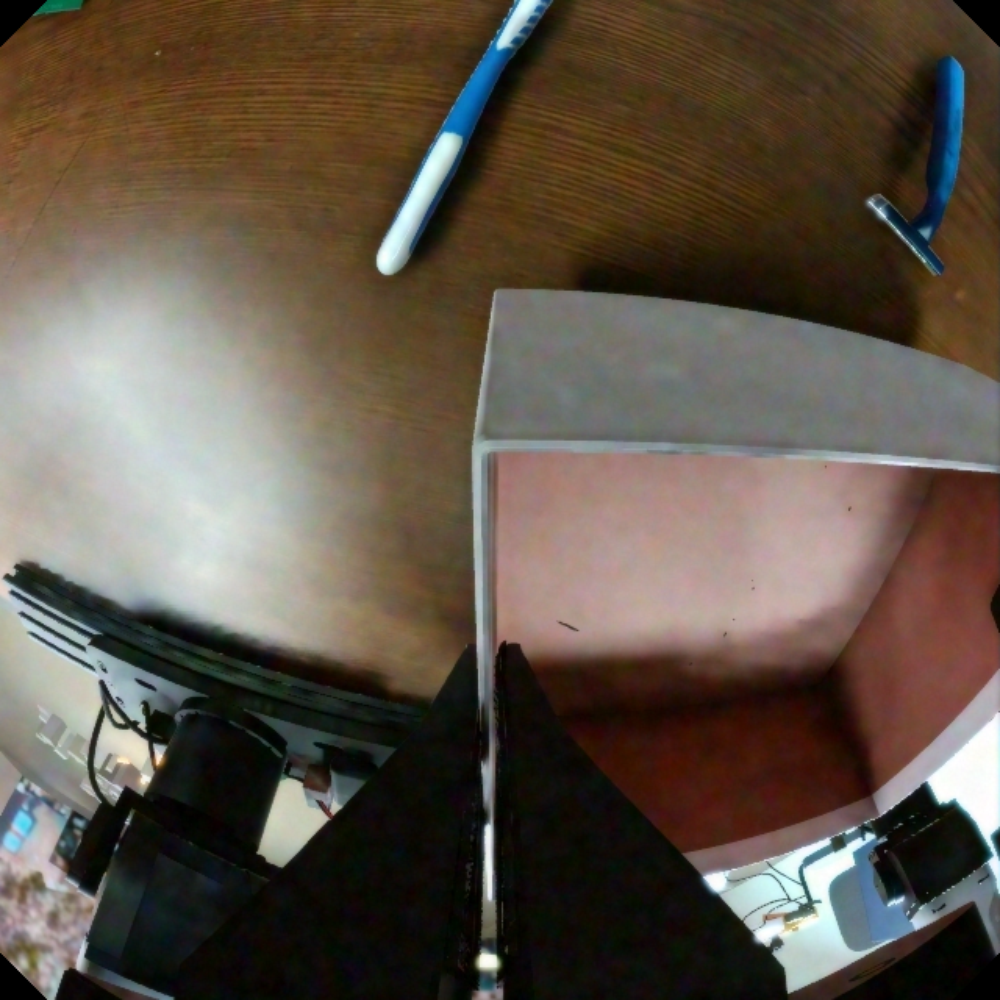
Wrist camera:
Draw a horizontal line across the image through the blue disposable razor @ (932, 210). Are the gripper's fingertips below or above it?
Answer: In the image, the gripper's fingertips are below the blue disposable razor @ (932, 210).
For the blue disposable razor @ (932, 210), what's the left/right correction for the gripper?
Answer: About 15.6 centimetres to the right, I think.
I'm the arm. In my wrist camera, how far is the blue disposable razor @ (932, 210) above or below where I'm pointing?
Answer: Shift 12.5 centimetres up to line up.
